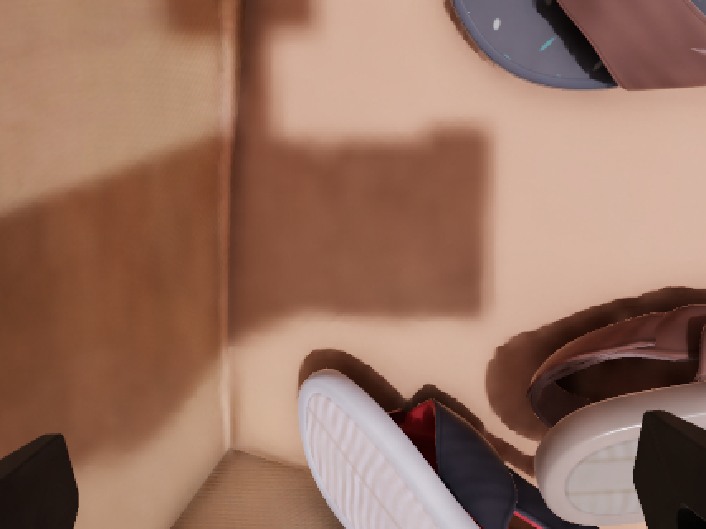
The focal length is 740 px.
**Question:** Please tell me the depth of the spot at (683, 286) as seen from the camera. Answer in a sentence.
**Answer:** The depth at the spot at (683, 286) is 0.25 meters.

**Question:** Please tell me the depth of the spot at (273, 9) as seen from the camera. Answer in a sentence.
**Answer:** The picture puts the spot at (273, 9) at a depth of 0.26 meters.

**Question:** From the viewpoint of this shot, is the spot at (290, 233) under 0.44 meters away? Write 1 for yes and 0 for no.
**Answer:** 1

